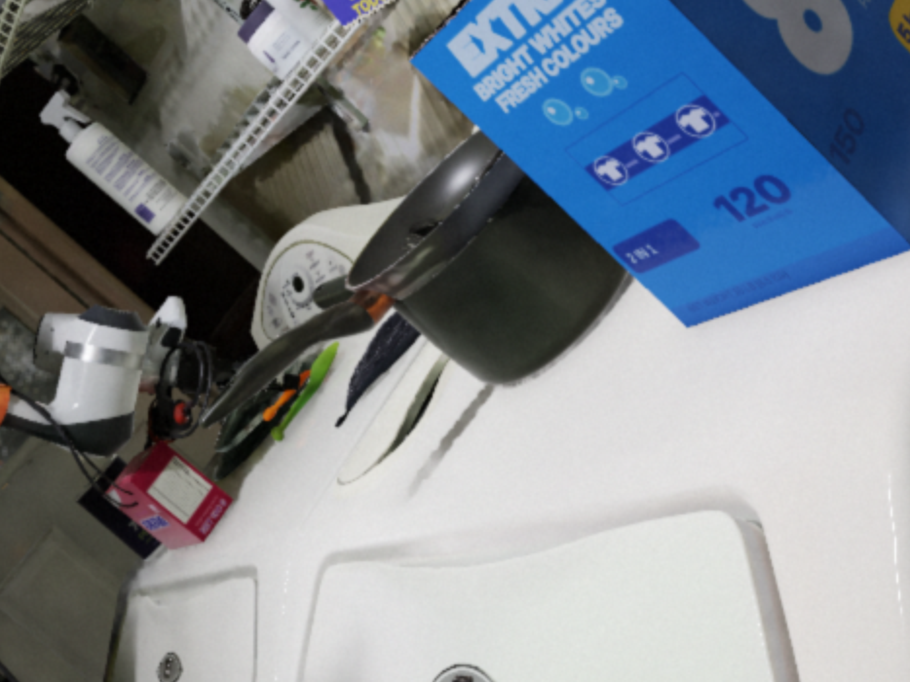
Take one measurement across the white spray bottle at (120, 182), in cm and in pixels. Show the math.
Actual size ≈ 7.8 cm
Opposite edges: (109, 196), (140, 160)
Size in the image = √((140 - 109)² + (196 - 160)²) = 48 px
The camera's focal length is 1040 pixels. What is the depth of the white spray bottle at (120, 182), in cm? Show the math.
Depth = focal length × actual size / size in the image = 1040 × 7.8 / 48 = 169.0 cm
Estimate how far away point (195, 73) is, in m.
1.911
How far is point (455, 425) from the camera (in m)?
0.868
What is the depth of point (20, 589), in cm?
255.9
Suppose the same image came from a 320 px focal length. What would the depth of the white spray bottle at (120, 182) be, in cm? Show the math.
Depth = focal length × actual size / size in the image = 320 × 7.8 / 48 = 52.0 cm
